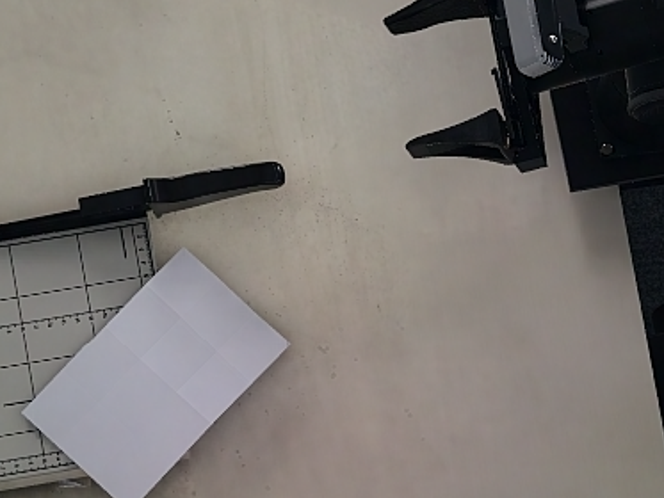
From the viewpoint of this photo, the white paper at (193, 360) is 8.9 feet away.
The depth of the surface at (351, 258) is 9.1 feet.
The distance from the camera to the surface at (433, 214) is 9.2 feet.
